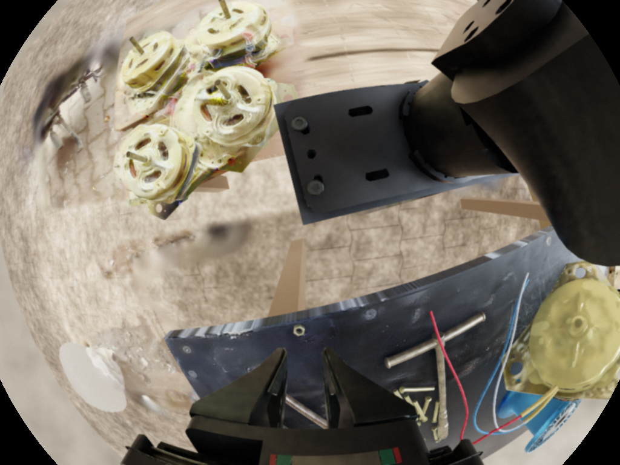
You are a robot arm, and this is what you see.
**Question:** What distance separates the surface at [151, 48] from the camera, in inches?
**Answer:** about 9.9 inches

**Question:** In this picture, how far from the camera is the cream-yellow motor at [160, 49], in inches?
**Answer:** about 10.0 inches

**Question:** How far back from the surface at [491, 148] is the surface at [305, 155] along the optical axis, in inches?
**Answer:** about 2.2 inches

**Question:** Judging from the image, how far is the cream-yellow motor at [160, 49] from the surface at [305, 155], in inches?
**Answer:** about 15.0 inches

